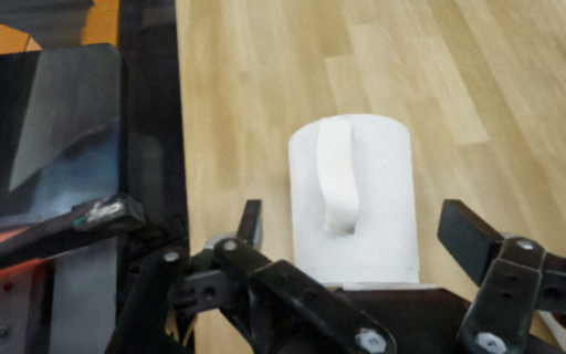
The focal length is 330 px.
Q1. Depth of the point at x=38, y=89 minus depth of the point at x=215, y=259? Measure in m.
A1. The point at x=38, y=89 is farther by 0.148 m.

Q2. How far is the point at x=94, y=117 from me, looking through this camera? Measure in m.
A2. Somewhere near 0.249 m.

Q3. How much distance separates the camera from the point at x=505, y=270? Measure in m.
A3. About 0.092 m.

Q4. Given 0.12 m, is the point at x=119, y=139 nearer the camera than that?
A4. Nope.

